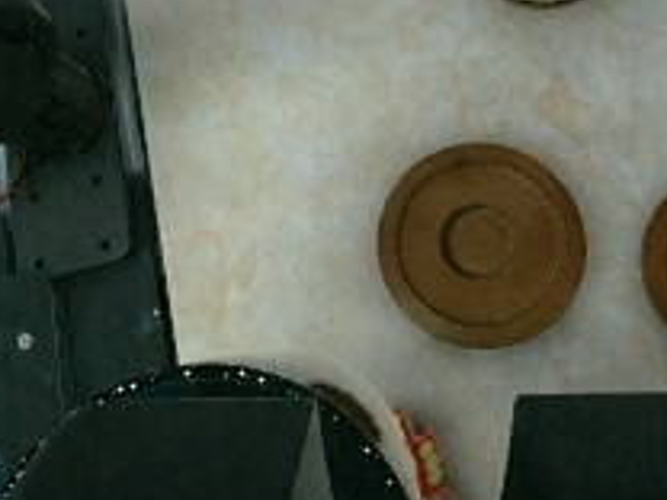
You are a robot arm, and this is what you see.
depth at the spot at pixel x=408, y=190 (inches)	13.8
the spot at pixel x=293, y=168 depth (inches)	14.8
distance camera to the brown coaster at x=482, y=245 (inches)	13.5
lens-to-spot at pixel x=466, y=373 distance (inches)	13.6
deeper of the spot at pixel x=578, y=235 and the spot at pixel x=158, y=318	spot at pixel x=158, y=318
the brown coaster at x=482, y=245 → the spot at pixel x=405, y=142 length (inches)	2.9
